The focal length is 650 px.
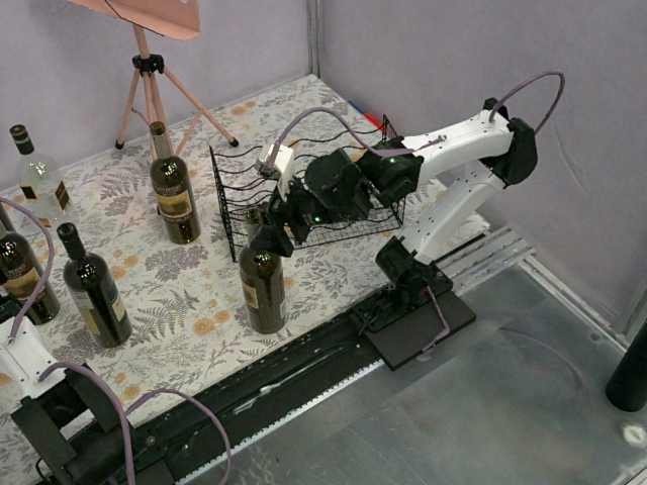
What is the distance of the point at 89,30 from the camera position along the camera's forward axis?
4.606 feet

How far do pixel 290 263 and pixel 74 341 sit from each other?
444 mm

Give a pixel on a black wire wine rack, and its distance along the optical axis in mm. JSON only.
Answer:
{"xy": [228, 218], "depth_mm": 1252}

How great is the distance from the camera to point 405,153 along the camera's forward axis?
3.126 ft

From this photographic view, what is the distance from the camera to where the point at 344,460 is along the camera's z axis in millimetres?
1064

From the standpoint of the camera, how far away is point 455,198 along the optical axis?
3.617ft

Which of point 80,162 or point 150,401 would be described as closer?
point 150,401

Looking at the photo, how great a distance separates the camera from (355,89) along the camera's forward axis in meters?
1.730

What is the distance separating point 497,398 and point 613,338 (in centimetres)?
26.6

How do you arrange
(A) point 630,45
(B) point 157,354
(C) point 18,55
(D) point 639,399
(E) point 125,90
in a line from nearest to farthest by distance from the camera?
(A) point 630,45, (D) point 639,399, (B) point 157,354, (C) point 18,55, (E) point 125,90

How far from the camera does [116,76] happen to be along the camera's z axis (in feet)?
4.946

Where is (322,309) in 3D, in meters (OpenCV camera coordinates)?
(-0.001, 0.131, 1.269)

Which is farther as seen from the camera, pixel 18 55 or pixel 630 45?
pixel 18 55

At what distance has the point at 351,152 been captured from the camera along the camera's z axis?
158.3 centimetres

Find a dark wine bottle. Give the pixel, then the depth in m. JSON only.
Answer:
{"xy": [97, 310], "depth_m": 1.126}

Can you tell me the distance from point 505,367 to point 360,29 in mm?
884

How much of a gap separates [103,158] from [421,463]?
3.397 ft

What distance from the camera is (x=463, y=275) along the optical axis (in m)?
1.320

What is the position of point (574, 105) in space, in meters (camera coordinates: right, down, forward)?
(0.435, -0.237, 1.127)
